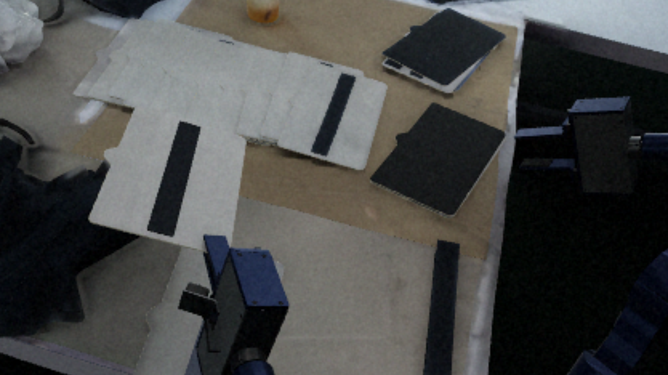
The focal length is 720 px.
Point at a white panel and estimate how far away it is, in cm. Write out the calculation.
Location: (338, 114)
Edge pixels: (288, 101), (376, 127)
Apparent span = √((376 - 288)² + (127 - 101)²) = 92 px
True span ≈ 17.2 cm
Depth = focal length × true span / apparent span = 720 × 17.2 / 92 = 134.6 cm
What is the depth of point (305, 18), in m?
1.58
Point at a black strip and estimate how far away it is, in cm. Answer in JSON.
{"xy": [444, 289], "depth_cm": 109.7}
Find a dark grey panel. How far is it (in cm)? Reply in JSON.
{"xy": [447, 47], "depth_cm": 155.2}
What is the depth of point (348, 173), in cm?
126.3
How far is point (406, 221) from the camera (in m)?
1.20
